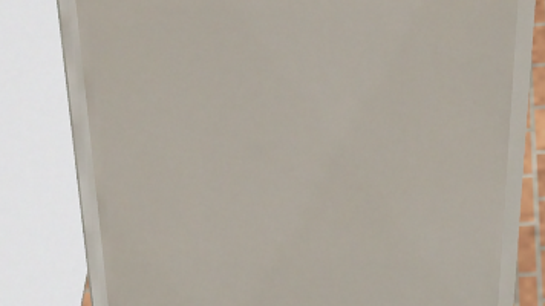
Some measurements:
Input: What's the depth of pixel (x=385, y=66) in this frame? Write numbers in words.
Output: Five centimetres.
Input: Camera-to-pixel (x=444, y=55) range? Write numbers in words.
Output: Five centimetres.
Input: the depth at pixel (x=296, y=94)? Write numbers in words.
Output: Five centimetres.
Input: depth of pixel (x=346, y=156)
Write numbers in words.
Output: Five centimetres.
Input: Camera-to-pixel (x=440, y=221) range? Write numbers in words.
Output: Five centimetres.
Input: camera to pixel (x=435, y=247) distance pls
Write numbers in words.
Output: Five centimetres.
Input: What distance is pixel (x=294, y=239) from the camera at? Write numbers in words.
Output: Five centimetres.
